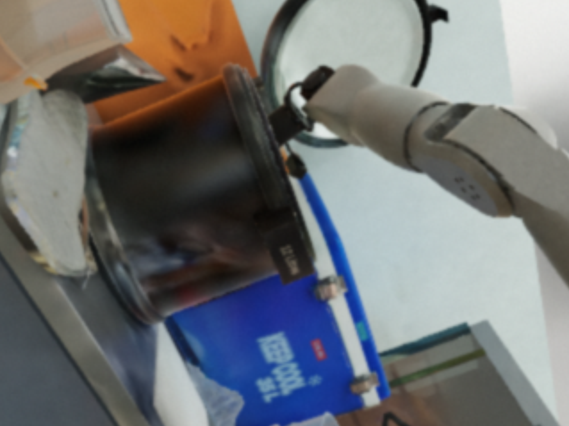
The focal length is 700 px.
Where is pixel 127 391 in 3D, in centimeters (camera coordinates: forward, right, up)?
(98.5, -22.5, -25.6)

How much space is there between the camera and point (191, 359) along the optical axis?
56.44 inches

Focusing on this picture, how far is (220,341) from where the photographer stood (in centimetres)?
142.0

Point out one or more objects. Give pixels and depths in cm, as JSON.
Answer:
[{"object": "translucent food container", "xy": [22, 38], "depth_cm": 80.2}, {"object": "white square sheet", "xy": [193, 423], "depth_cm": 128.2}, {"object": "flat grey slab", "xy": [49, 209], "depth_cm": 83.1}, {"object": "crumpled plastic bag", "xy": [216, 400], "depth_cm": 146.5}, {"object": "black rice cooker", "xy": [213, 209], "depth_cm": 106.3}]

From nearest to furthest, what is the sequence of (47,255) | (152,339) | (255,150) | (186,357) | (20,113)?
1. (47,255)
2. (20,113)
3. (255,150)
4. (152,339)
5. (186,357)

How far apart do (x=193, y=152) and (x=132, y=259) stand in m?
0.191

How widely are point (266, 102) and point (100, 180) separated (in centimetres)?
43.6

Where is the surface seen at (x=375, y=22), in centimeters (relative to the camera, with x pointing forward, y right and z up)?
(142.4, 18.1, 38.2)

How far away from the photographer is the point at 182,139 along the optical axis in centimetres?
108.0

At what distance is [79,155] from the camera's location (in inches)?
39.10

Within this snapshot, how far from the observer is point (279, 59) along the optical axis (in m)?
1.351

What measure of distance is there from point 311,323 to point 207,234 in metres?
0.449

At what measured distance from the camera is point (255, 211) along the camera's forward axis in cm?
107.3

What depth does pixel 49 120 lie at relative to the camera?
95.2 centimetres

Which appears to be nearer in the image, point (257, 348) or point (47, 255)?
point (47, 255)

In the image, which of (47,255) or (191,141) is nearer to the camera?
(47,255)

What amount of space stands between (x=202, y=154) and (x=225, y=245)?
0.480 ft

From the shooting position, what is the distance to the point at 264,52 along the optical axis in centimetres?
134.5
